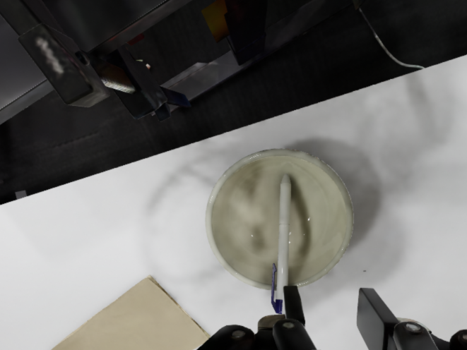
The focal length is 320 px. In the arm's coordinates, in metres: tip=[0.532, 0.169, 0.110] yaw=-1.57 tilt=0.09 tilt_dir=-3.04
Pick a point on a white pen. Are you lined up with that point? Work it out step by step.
White pen: at (284, 239)
Going straight down, the gripper lands at: (295, 210)
Gap right in the image ≈ -0.014 m
Gap up in the image ≈ -0.016 m
Image right, in the arm's axes = (cos(yaw), sin(yaw)) = (cos(-1.57), sin(-1.57)) = (0.001, -1.000)
Image up, in the arm's axes = (-sin(yaw), cos(yaw)) = (1.000, 0.001)
Move = gap right × image right + gap up × image up = -0.014 × (0.001, -1.000) + (-0.016) × (1.000, 0.001) = (-0.016, 0.014) m
Target = tip + move = (0.532, 0.169) + (-0.016, 0.014) = (0.516, 0.183) m
Distance to move = √((-0.016)² + 0.014²) = 0.021 m
Lined up (within 0.02 m)? 0.021 ≥ 0.02, so no
